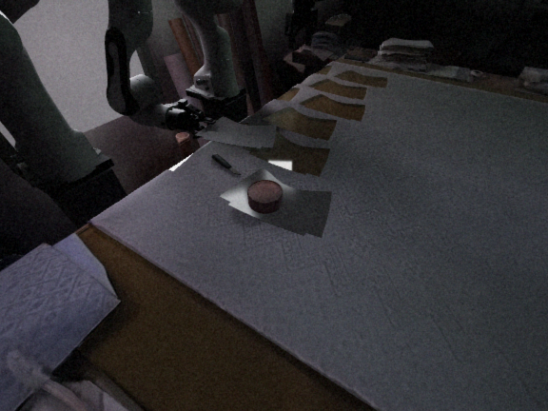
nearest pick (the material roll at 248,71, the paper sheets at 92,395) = paper sheets
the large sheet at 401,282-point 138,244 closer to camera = large sheet at 401,282
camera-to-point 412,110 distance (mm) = 1047
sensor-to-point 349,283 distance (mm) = 498
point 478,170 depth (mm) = 751
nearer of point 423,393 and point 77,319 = point 423,393
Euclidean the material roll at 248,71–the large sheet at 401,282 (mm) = 2018
